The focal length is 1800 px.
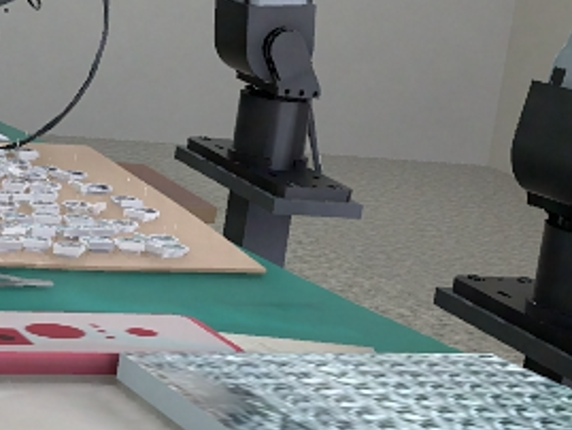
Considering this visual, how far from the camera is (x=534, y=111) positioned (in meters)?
1.114

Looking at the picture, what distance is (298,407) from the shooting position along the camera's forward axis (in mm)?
788

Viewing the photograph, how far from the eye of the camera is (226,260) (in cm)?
116.5

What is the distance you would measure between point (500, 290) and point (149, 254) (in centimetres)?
23.1

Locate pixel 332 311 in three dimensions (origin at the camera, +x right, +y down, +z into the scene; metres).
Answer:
(0.027, 0.057, 1.083)

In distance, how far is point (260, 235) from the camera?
1.541 metres

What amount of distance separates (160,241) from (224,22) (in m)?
0.382

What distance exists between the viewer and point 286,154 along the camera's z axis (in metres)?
1.522

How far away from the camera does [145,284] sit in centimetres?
109.4

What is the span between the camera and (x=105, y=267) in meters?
1.107

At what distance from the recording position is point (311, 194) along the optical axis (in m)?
1.462

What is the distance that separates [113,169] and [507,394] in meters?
0.636

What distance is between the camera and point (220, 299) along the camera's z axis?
1080 millimetres

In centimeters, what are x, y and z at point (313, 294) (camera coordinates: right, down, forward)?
(1.7, 4.9, 112.4)

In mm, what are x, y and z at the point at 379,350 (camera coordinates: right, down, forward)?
(51, 74, 1001)
